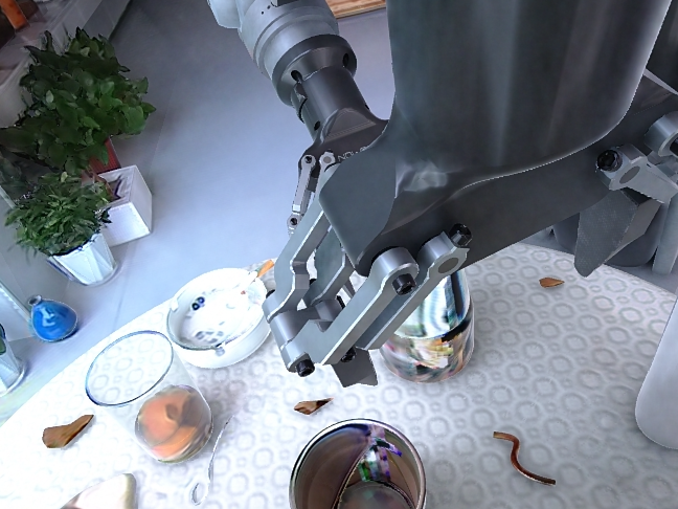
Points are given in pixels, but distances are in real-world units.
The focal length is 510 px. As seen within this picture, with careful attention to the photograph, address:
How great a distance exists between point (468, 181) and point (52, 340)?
1.53 meters

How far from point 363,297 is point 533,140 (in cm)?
5.3

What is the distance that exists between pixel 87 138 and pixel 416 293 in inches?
71.92

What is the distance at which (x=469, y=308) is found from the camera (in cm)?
36.0

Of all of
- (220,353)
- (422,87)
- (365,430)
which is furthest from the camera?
(220,353)

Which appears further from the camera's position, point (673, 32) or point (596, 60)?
point (673, 32)

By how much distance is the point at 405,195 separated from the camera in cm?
11.2

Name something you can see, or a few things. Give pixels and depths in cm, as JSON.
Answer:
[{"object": "cup", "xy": [369, 505], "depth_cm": 32.0}, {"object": "reddish-brown curved strand", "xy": [552, 483], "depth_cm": 31.2}, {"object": "clear glass", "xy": [168, 418], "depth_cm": 33.5}]

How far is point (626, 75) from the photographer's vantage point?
0.09 metres

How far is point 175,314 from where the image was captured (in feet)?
1.49

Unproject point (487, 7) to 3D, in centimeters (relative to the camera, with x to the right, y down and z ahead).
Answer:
(2.1, -3.5, 7.3)

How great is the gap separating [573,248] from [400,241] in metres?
0.78

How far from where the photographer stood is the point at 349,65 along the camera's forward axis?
0.39m

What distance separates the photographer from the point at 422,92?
0.10 meters

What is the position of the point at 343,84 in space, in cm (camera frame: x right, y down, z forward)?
(0.4, -12.5, 37.7)

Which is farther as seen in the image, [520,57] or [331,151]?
[331,151]

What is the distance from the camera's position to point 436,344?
34.8 centimetres

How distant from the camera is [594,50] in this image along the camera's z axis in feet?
0.25
